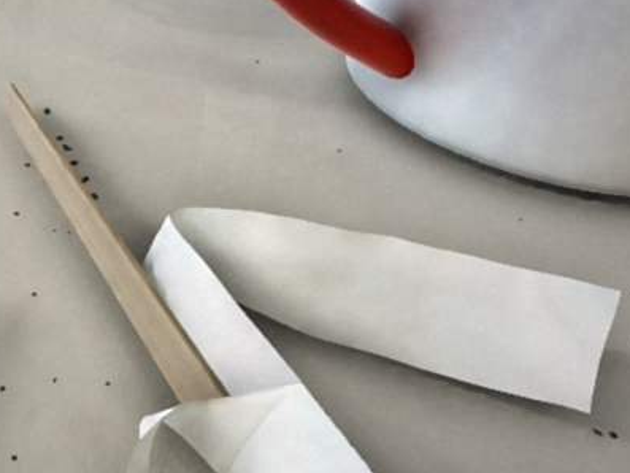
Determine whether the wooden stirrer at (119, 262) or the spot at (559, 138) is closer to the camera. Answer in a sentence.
From the camera's viewpoint, the closer of the wooden stirrer at (119, 262) and the spot at (559, 138) is the wooden stirrer at (119, 262).

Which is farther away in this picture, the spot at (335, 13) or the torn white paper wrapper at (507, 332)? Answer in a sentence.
Ranking the spot at (335, 13) and the torn white paper wrapper at (507, 332) by depth, the farther comes out as the spot at (335, 13).

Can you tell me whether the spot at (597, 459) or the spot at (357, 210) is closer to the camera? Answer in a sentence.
Looking at the spot at (597, 459) and the spot at (357, 210), the camera sits closer to the spot at (597, 459).

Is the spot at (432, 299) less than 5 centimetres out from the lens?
No.

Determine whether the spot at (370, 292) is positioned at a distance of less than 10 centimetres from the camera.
Yes.

